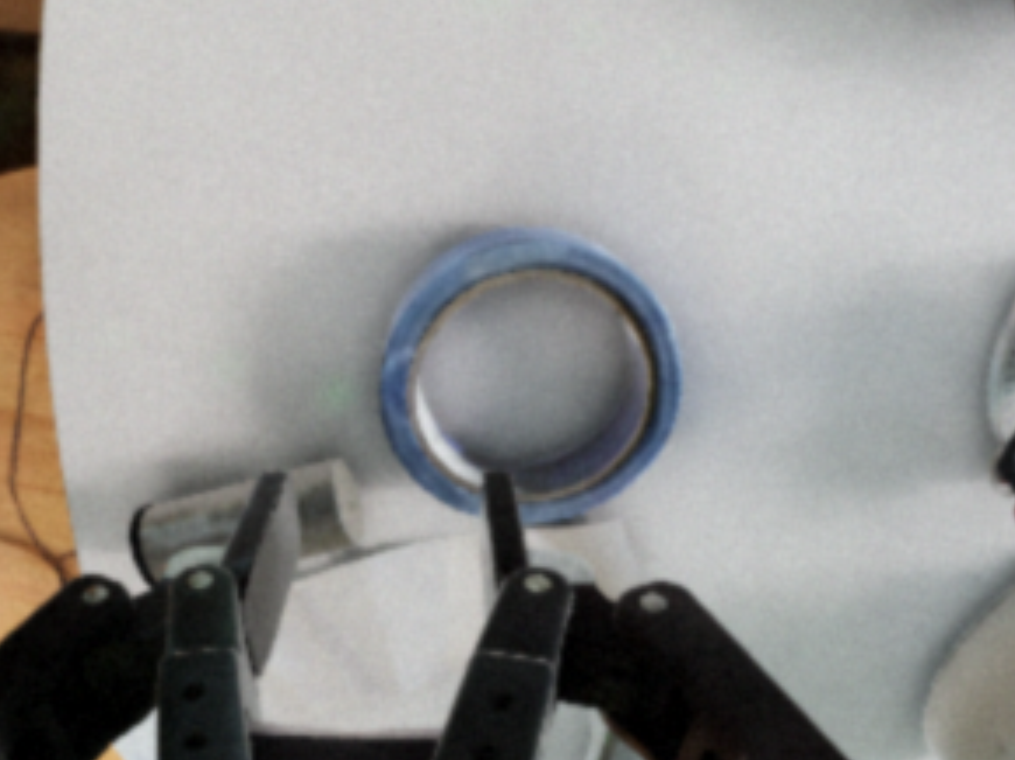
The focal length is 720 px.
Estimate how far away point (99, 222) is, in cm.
22.7
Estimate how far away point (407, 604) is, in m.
0.285
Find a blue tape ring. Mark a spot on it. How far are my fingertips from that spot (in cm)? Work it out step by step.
Where the fingertips would meet: pixel (387, 502), depth ~ 16.2 cm
Blue tape ring: pixel (596, 467), depth ~ 23.8 cm
Forward = object depth - fingertip depth = 23.8 - 16.2 = 7.6 cm
Right of the fingertips ~ 6.4 cm
Down from the fingertips ~ 0.1 cm
Straight-line distance = sqrt(forward**2 + right**2 + down**2) = sqrt(7.6**2 + 6.4**2 + 0.1**2) = 9.9 cm
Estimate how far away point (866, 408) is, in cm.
25.3
